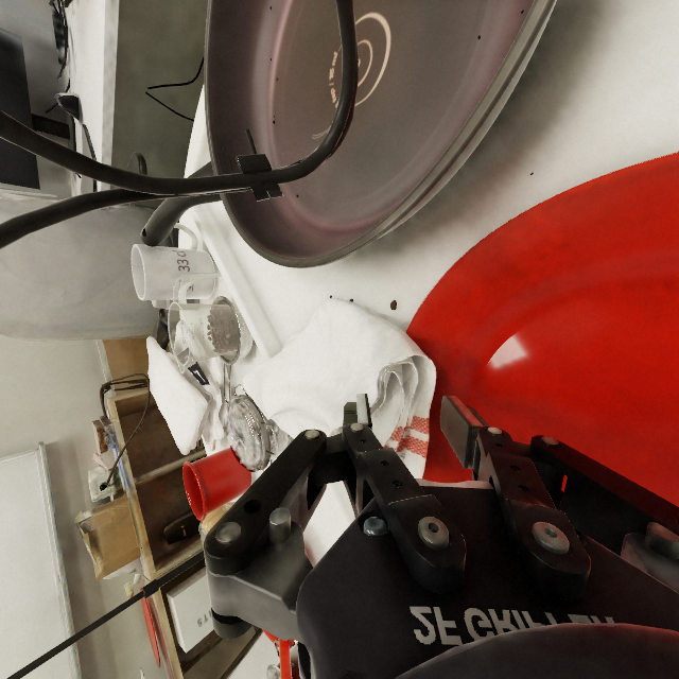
Can you tell how far the point at (99,613) is from the camera? -> 42.5 inches
i need the depth for the point at (87,323) -> 41.3 inches
How far off is the folded towels at pixel (176,392) from whoever took this picture? -> 18.3 inches
how far the round metal kitchenware at pixel (247,453) from the folded towels at pixel (176,392) -> 8.3 inches
What's the depth to the point at (572,185)? -> 5.6 inches
How far away does the round metal kitchenware at pixel (247,453) sit from the point where this was shot? -> 13.3 inches
